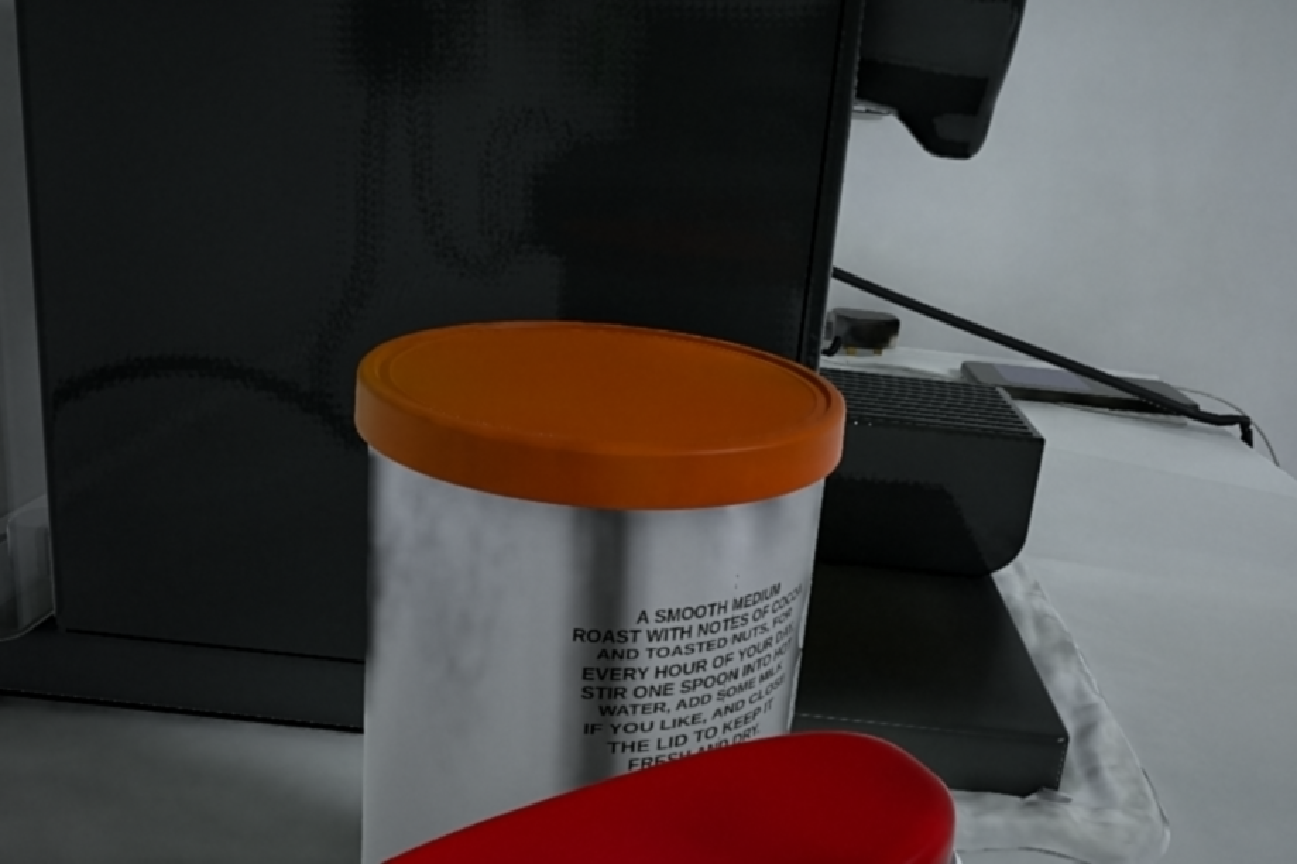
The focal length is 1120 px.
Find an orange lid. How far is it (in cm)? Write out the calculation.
Location: (545, 434)
Edges: (355, 399), (843, 432)
Size in the image = √((843 - 355)² + (432 - 399)²) = 489 px
Physical size ≈ 7.0 cm
Distance from the camera = focal length · physical size / size in the image = 1120 · 7.0 / 489 = 16.0 cm
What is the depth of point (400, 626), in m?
0.162
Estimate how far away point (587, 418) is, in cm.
15.7
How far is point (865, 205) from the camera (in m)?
0.824
